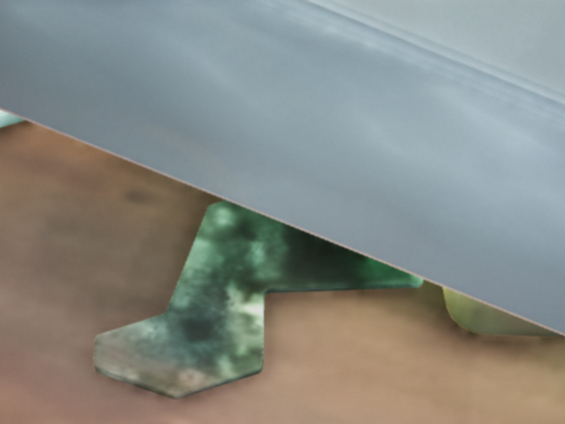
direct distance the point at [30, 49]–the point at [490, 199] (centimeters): 8.8
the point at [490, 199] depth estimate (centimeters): 32.9
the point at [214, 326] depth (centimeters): 43.0
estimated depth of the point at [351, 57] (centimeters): 31.0
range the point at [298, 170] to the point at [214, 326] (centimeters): 9.6
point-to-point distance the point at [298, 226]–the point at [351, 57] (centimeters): 5.7
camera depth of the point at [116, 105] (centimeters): 34.6
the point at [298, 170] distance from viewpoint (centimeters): 34.3
